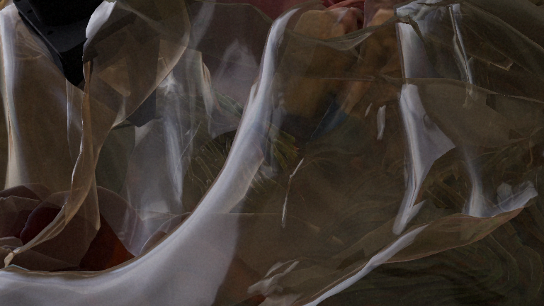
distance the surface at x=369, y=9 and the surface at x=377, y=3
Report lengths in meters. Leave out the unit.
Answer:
0.013
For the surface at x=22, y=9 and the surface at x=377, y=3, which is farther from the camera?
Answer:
surface at x=377, y=3
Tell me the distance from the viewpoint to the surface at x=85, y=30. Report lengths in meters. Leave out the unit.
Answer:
0.570
